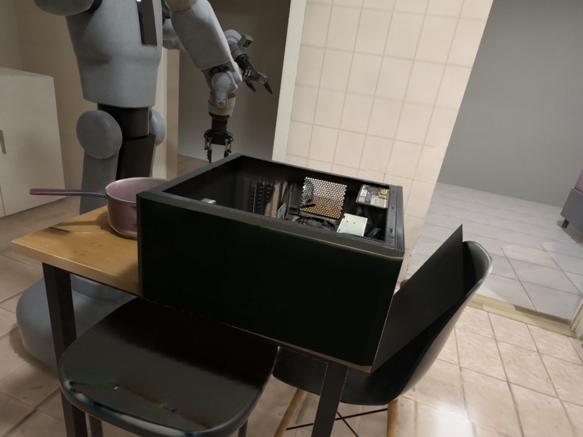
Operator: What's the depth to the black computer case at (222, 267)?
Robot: approx. 55.1 centimeters
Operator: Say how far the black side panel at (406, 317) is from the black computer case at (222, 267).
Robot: approx. 59.6 centimeters
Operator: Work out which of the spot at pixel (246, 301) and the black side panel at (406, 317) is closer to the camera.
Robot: the spot at pixel (246, 301)
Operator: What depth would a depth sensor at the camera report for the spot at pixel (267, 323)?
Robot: approx. 56.4 centimeters
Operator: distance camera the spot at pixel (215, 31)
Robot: approx. 85.0 centimeters
